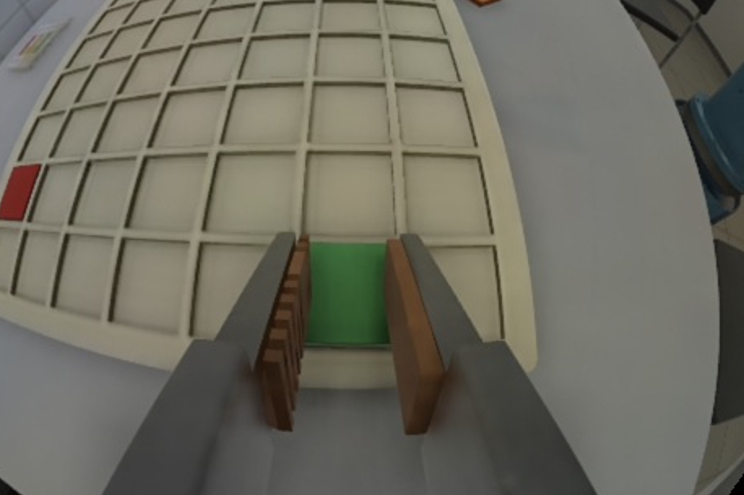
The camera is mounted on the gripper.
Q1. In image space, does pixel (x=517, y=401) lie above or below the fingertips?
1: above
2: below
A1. 2: below

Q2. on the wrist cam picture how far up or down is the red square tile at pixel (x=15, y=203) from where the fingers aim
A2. 0.8 cm up

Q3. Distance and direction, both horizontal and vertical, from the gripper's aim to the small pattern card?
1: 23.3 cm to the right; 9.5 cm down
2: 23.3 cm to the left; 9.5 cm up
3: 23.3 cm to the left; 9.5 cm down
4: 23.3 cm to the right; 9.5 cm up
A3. 2: 23.3 cm to the left; 9.5 cm up

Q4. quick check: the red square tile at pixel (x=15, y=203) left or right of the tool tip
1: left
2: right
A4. 1: left

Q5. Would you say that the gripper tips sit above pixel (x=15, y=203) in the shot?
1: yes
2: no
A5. 2: no

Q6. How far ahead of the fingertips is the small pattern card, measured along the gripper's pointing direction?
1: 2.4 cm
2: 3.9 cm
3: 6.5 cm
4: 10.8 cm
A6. 4: 10.8 cm

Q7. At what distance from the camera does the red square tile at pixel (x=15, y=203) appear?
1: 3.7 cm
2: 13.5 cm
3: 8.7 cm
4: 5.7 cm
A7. 3: 8.7 cm

